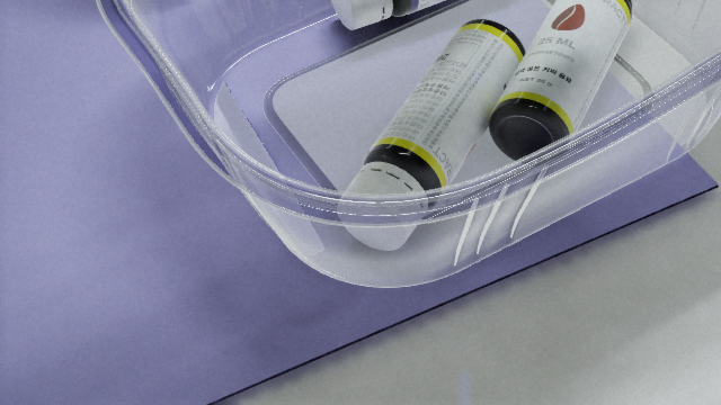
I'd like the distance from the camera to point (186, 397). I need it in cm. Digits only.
31.6
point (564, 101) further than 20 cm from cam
yep
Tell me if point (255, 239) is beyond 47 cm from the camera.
nope
